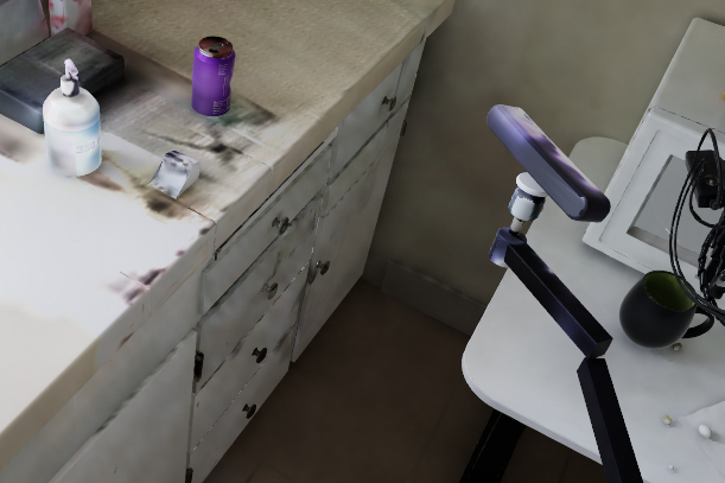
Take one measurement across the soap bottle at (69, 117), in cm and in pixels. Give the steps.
True span ≈ 7.6 cm
Opposite edges: (44, 119), (99, 116)
Span in the image = √((99 − 44)² + (119 − 116)²) = 55 px
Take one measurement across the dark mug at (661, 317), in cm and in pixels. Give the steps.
True span ≈ 10.9 cm
Opposite edges: (632, 286), (681, 338)
Span in the image = √((681 − 632)² + (338 − 286)²) = 71 px
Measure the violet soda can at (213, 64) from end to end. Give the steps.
True span ≈ 12.5 cm
Opposite edges: (211, 116), (215, 36)
Span in the image = √((215 − 211)² + (116 − 36)²) = 80 px
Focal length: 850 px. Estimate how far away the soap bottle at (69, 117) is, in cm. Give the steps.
Depth = focal length × true span / span in the image = 850 × 7.6 / 55 = 117.5 cm
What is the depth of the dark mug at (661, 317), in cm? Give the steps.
Depth = focal length × true span / span in the image = 850 × 10.9 / 71 = 130.5 cm
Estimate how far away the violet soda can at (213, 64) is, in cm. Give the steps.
Depth = focal length × true span / span in the image = 850 × 12.5 / 80 = 132.8 cm
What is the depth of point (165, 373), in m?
1.37
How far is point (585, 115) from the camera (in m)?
1.82
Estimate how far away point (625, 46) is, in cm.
169.0
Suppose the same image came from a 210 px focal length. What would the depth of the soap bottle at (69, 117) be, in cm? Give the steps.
Depth = focal length × true span / span in the image = 210 × 7.6 / 55 = 29.0 cm
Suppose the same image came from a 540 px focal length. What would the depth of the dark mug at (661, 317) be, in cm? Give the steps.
Depth = focal length × true span / span in the image = 540 × 10.9 / 71 = 82.9 cm
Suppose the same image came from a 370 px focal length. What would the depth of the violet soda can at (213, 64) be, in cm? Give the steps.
Depth = focal length × true span / span in the image = 370 × 12.5 / 80 = 57.8 cm
